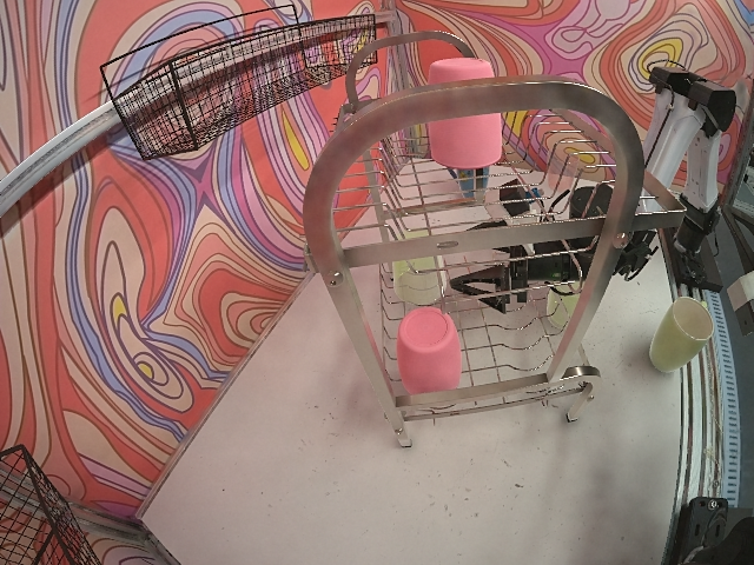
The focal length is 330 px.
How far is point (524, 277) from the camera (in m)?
0.370
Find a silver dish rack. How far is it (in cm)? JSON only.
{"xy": [458, 102], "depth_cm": 10.5}
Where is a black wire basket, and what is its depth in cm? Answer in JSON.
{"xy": [372, 17], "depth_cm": 39.8}
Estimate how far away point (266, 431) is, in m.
0.445
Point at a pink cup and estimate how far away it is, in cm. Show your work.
Position in the image: (437, 351)
Edge pixels: (397, 353), (460, 345)
Apparent size = √((460 - 397)² + (353 - 345)²) = 64 px
Real size ≈ 6.7 cm
Depth = focal length × real size / apparent size = 330 × 6.7 / 64 = 34.5 cm
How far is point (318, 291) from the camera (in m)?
0.633
